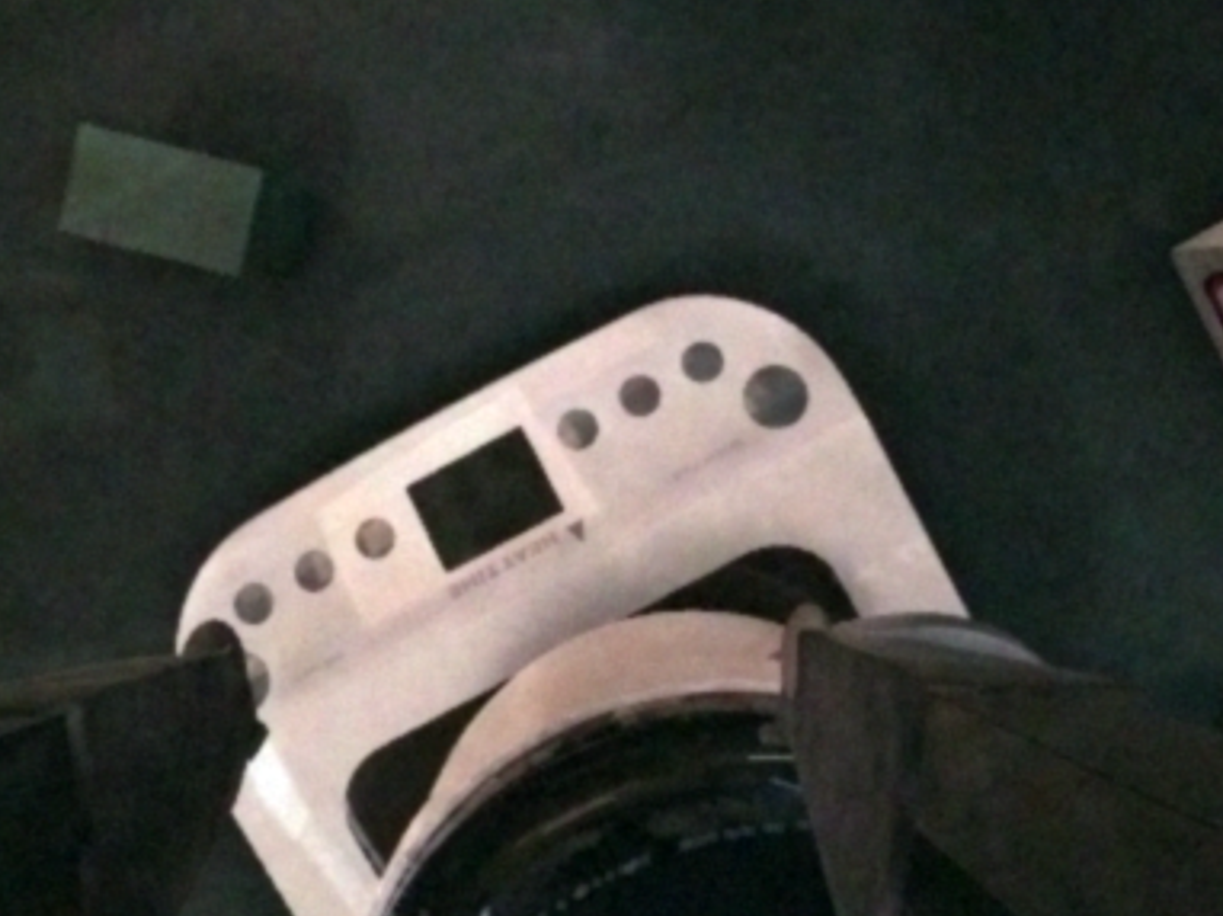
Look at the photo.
- Say the depth of the small block at (219, 209).
- 192mm
- Hey, how wide's the small block at (219, 209)?
- 21mm
- The small block at (219, 209), length end to end?
- 47mm
